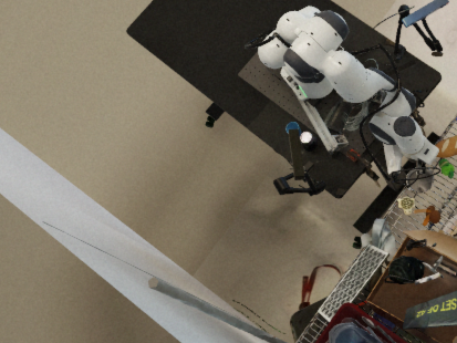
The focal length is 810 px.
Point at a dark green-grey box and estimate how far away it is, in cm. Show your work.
Pixel: (426, 314)
Edges: (439, 296), (450, 326)
Apparent span = sqrt((450 - 439)**2 + (326 - 296)**2) = 32 px
Real span ~ 10.2 cm
Distance from the camera = focal length * real span / apparent span = 810 * 10.2 / 32 = 258.2 cm
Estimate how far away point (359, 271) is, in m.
2.766
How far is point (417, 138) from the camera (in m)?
2.560
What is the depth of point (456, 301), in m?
2.478
